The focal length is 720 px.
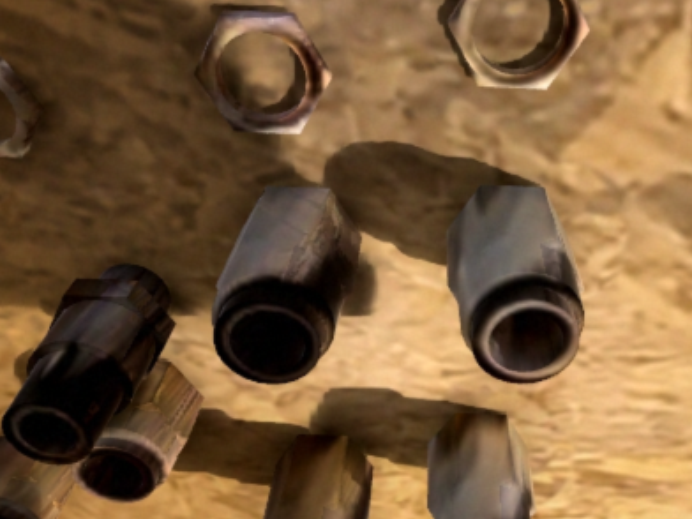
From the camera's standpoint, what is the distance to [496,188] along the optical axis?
0.165m

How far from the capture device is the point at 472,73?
150mm

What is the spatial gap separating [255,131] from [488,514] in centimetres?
10.8

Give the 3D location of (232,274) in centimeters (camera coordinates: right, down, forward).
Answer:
(-2.2, 0.3, 14.7)

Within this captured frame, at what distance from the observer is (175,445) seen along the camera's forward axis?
195 millimetres

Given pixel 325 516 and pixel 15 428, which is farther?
pixel 325 516

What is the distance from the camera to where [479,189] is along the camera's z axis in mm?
166

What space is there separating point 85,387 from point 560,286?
0.099 meters

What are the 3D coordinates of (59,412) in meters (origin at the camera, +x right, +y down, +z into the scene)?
(-0.056, 0.030, 0.149)

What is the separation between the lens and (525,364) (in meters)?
0.142

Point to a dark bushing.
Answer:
[129,311]

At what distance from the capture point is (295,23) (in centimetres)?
14.9

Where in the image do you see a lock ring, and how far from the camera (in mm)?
[549, 67], 147 mm

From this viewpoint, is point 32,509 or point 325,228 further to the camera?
point 32,509

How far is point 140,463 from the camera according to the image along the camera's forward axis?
0.185 metres

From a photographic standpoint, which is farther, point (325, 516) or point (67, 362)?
point (325, 516)

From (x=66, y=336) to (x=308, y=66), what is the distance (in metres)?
0.078

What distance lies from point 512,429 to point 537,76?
104 mm

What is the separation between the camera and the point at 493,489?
7.17 inches
